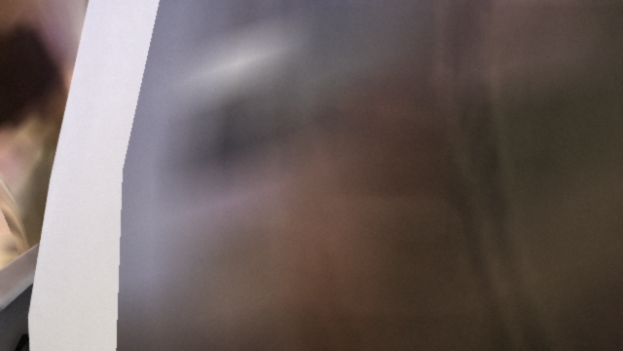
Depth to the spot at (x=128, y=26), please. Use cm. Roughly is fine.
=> It's about 3 centimetres away.
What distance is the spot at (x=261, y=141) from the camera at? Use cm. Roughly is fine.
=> It's roughly 2 centimetres from the lens.
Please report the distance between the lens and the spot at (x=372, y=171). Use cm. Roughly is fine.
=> Depth: 2 centimetres.
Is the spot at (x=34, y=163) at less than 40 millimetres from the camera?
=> No
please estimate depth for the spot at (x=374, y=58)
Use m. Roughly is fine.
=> Approximately 0.02 metres.
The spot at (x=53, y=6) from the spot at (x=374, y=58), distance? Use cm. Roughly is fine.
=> It comes to 11 centimetres.
